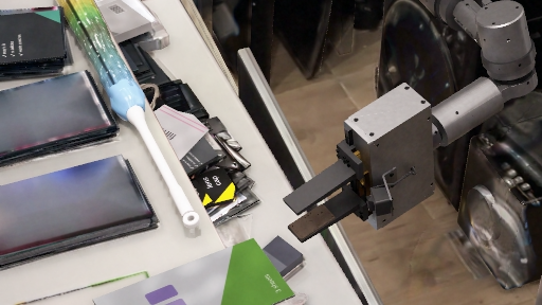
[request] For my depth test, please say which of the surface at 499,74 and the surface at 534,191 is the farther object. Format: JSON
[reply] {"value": "surface at 534,191"}
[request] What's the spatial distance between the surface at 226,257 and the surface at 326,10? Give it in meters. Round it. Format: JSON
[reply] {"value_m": 1.9}
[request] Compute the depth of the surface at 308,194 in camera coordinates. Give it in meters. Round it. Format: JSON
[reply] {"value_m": 1.5}
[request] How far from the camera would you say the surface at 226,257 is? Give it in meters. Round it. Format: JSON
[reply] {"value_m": 1.5}
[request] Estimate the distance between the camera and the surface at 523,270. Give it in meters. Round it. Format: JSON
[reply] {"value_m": 3.0}
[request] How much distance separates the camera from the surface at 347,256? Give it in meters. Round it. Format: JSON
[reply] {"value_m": 2.3}
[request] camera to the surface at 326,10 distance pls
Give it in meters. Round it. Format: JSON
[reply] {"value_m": 3.4}
